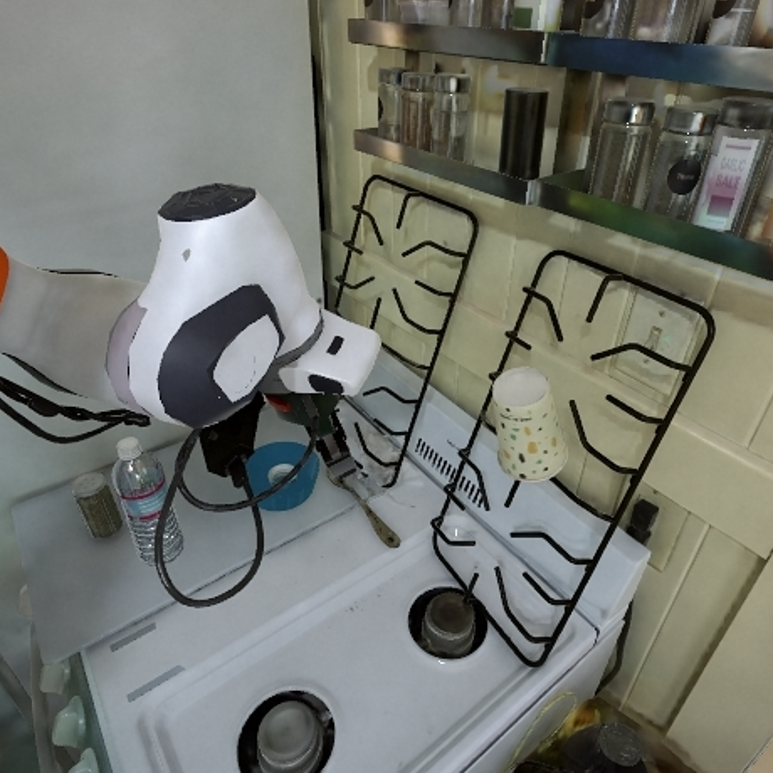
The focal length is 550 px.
Q: Between the black metal rack near (636, 414) and the patterned cream paper cup near (526, 420), how far is it? In millimetres, please. Number only.
A: 105
Q: Give me the width of the patterned cream paper cup, please. In millimetres, please. Number only.
A: 66
Q: Let me know the length of the patterned cream paper cup. In millimetres, please. Number only.
A: 129
Q: distance from camera to the black metal rack near (636, 414)? In millimetres, please. Number only.
A: 530
